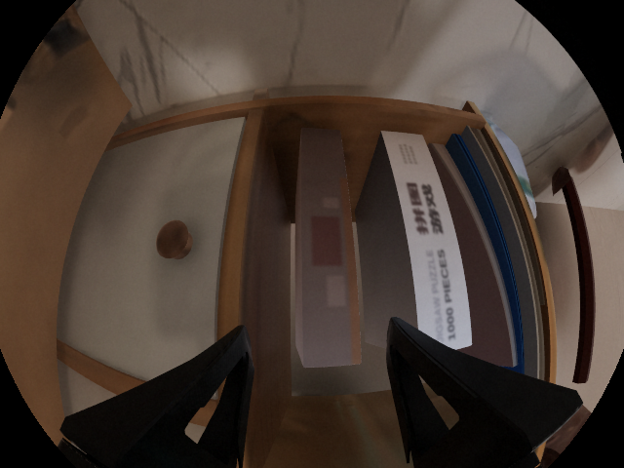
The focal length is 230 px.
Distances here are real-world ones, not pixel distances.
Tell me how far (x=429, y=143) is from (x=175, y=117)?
0.926 ft

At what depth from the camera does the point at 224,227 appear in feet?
0.484

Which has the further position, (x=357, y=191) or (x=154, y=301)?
(x=357, y=191)

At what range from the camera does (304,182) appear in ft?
0.609

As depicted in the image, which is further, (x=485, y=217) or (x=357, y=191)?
(x=357, y=191)

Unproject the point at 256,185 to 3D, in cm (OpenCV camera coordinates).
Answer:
(-4.4, -3.8, 17.5)

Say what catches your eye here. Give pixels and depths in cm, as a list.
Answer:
- puzzle box [413,212]: 17.7 cm
- greyish mauve box [322,304]: 15.0 cm

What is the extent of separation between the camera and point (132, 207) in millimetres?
154

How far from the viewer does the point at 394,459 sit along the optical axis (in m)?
0.111

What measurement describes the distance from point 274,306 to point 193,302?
0.381 ft

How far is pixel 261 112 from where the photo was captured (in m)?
0.186

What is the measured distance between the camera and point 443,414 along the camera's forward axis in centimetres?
17.2

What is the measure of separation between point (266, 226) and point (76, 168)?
21.4cm

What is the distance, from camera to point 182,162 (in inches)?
6.63

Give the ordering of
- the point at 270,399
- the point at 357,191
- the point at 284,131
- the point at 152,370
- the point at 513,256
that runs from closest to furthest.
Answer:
the point at 152,370, the point at 513,256, the point at 270,399, the point at 284,131, the point at 357,191

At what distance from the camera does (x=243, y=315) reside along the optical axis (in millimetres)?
129

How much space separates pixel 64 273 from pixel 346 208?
0.288 meters

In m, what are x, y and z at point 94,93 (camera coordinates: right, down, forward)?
(-0.236, -0.153, 0.131)
